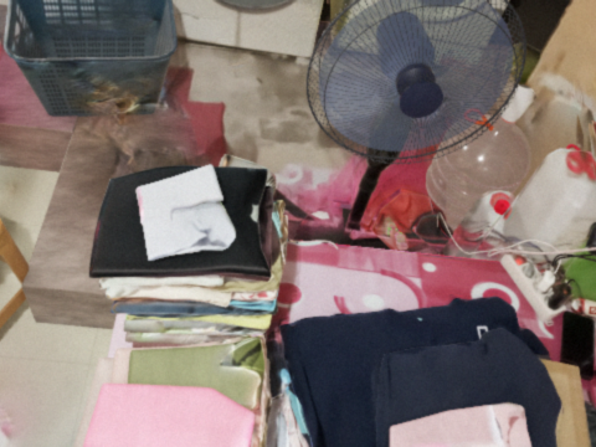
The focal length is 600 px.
For this image, is the camera closer to the standing fan at x=412, y=72 or not, when compared with the point at x=576, y=284? Reply YES or NO.
YES

distance camera the point at x=523, y=104
Use meters. Tell me briefly.
Roughly 1.66 m.

depth of the folded green garment at x=173, y=366
Use meters. Answer in a sentence.
Its depth is about 1.03 m.

What depth would a depth sensor at the camera report for the point at x=276, y=417 (meters)? Answer in a sentence.
It's roughly 1.21 m from the lens.

Range to the point at x=461, y=401 (meters)? Tell me briefly.
Close to 1.26 m.

Less than 3 m from the camera: is that where the point at x=592, y=219 is? Reply YES or NO.
YES

